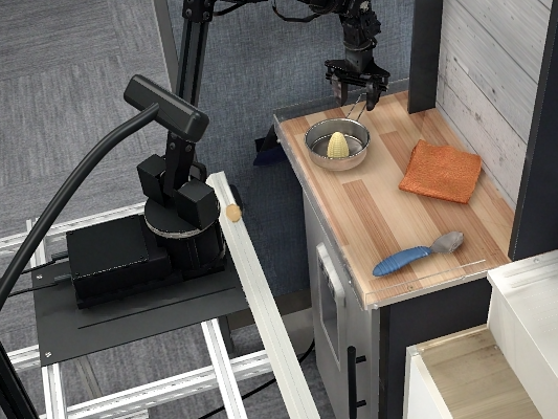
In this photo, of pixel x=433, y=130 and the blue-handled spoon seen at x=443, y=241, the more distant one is pixel x=433, y=130.
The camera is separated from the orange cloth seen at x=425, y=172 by 114.9 centimeters.
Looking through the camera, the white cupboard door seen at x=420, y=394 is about 108.1 centimeters away.
